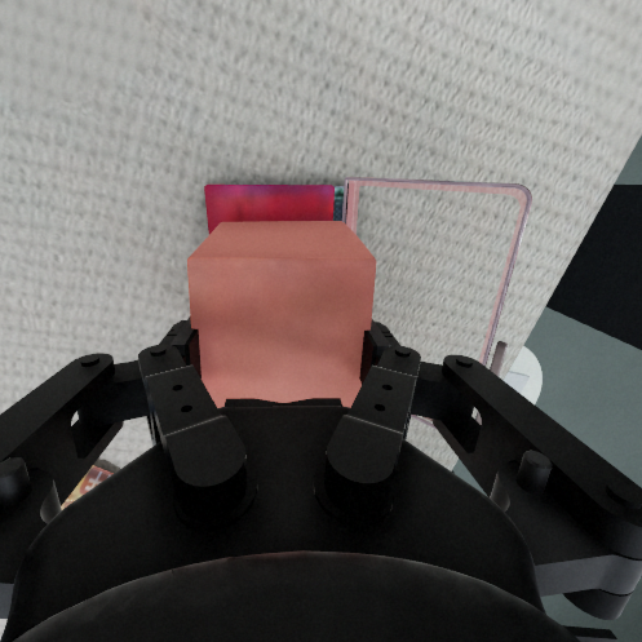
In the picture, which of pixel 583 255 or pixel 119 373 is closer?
pixel 119 373

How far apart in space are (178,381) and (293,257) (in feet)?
0.196

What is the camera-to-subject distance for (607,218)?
0.349 metres

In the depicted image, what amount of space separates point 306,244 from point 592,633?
616mm

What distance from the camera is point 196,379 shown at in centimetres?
8.2

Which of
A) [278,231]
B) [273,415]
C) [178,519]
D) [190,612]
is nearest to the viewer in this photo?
[190,612]

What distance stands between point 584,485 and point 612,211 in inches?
15.58

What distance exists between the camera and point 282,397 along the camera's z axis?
13.9 cm

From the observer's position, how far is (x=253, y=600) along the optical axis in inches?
0.94

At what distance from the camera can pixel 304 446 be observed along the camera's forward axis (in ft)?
0.239

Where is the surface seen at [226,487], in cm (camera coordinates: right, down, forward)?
(-1.6, 2.7, 5.4)

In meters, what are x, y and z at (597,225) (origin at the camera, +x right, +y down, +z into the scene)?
(0.287, -0.103, 0.357)

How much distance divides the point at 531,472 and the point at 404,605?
0.062m

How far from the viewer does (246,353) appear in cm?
12.9

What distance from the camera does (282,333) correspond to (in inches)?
5.02

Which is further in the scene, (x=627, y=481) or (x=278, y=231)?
(x=278, y=231)

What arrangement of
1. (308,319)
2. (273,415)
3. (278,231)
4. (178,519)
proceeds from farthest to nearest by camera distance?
1. (278,231)
2. (308,319)
3. (273,415)
4. (178,519)

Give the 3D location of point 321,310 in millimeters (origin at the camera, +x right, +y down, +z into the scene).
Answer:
(-1, -5, 126)

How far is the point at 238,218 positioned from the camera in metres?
0.173

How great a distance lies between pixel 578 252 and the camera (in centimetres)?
37.1

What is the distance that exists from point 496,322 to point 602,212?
323 millimetres

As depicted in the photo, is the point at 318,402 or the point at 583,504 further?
the point at 318,402
